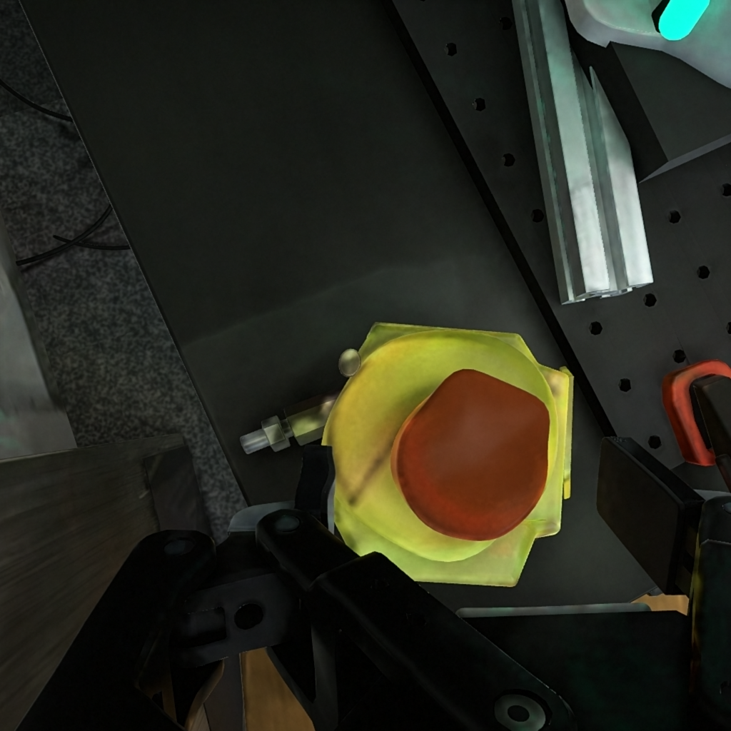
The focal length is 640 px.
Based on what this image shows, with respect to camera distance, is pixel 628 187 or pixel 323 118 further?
pixel 323 118

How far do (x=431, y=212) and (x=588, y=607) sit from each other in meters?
0.20

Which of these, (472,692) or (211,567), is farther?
(211,567)

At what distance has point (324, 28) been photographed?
0.27 metres

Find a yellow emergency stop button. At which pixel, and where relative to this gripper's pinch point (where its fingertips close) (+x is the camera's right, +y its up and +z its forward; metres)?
(470, 446), offset (0.001, 0.006, -0.008)

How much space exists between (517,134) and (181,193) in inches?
5.46

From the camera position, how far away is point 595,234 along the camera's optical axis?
0.23 metres

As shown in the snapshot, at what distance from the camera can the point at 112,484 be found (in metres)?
0.66

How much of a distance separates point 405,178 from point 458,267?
43 millimetres

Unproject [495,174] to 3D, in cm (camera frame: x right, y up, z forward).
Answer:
(5.2, 7.7, 25.6)

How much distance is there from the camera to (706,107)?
220 mm

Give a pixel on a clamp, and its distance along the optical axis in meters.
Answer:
(691,442), 0.247 meters

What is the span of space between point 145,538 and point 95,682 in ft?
0.11

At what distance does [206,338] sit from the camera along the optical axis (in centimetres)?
25.9

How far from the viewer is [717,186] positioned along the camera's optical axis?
0.26m

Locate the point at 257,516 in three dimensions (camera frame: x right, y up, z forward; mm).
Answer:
(-22, -31, 129)

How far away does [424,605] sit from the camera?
0.09 meters

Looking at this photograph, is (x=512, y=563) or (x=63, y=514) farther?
(x=63, y=514)

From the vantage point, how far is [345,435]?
0.615 ft
